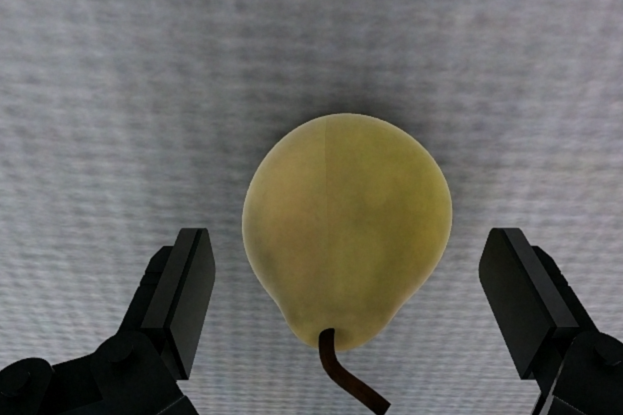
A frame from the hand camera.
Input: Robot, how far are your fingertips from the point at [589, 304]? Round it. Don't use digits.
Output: eighteen centimetres
